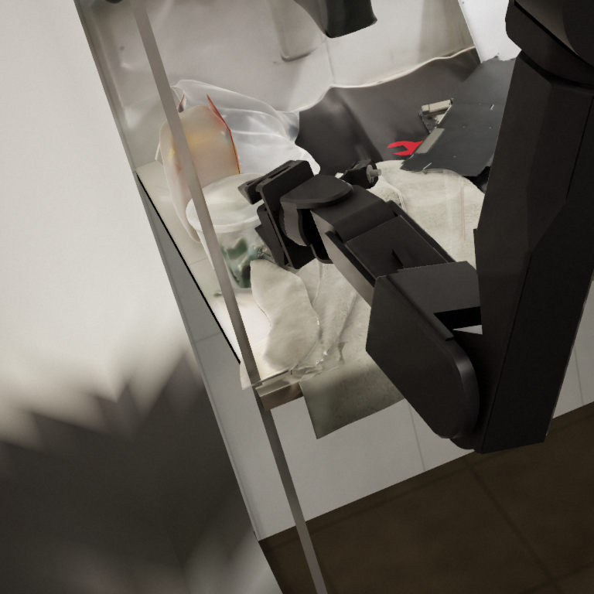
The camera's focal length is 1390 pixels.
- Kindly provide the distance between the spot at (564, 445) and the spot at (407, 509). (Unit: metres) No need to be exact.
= 0.3
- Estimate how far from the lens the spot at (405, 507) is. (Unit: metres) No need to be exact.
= 2.3
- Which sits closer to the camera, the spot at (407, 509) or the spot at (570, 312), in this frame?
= spot at (570, 312)
